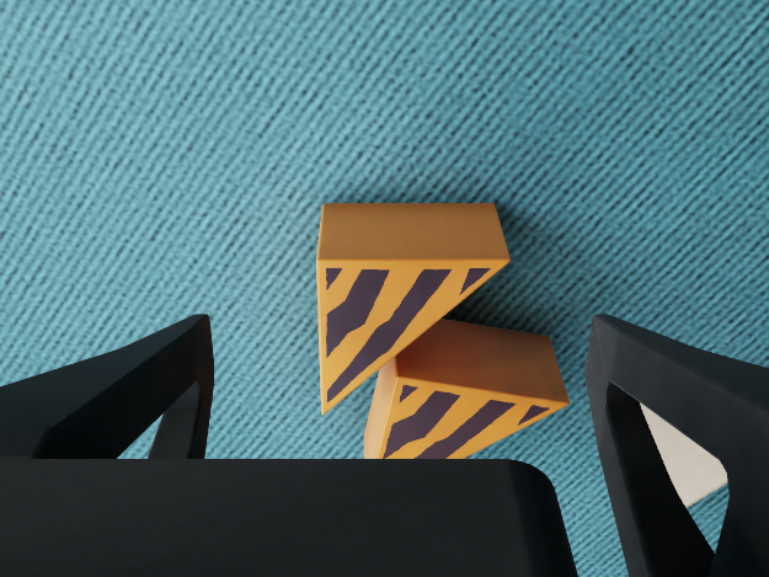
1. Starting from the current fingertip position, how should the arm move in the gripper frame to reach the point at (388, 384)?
0.1 in to the left / 1.2 in down / 1.3 in forward
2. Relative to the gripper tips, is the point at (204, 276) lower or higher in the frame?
higher
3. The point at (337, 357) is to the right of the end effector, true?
nope
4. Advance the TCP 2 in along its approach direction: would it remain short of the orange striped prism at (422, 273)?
nope
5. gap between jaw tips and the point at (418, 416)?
approx. 1.7 in
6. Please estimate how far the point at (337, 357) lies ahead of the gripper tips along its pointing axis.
approx. 0.9 in
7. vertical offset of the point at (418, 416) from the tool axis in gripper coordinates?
1.4 in down
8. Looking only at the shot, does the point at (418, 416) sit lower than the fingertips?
yep
